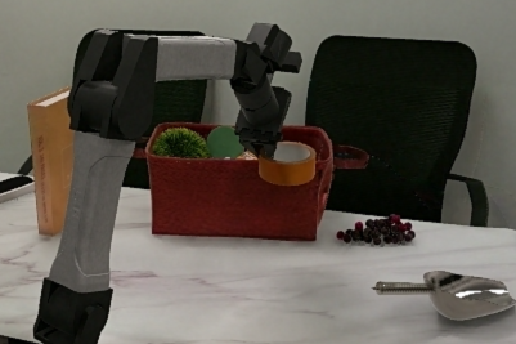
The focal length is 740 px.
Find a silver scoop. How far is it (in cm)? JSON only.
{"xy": [479, 302], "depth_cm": 110.1}
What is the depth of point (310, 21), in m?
2.148
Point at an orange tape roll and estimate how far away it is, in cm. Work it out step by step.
Pixel: (287, 172)
Opposite edges: (258, 163), (314, 163)
Span in pixels = 314 − 258 = 56 px
Physical span ≈ 9.3 cm
Distance from the camera = focal length × physical span / span in pixels = 740 × 9.3 / 56 = 122.9 cm
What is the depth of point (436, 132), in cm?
199.3
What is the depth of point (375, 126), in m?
2.050
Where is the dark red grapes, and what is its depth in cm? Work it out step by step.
Pixel: (399, 228)
Opposite edges: (337, 232), (411, 227)
Span in pixels = √((411 − 337)² + (232 − 227)²) = 74 px
Physical span ≈ 14.9 cm
Distance from the camera = focal length × physical span / span in pixels = 740 × 14.9 / 74 = 149.0 cm
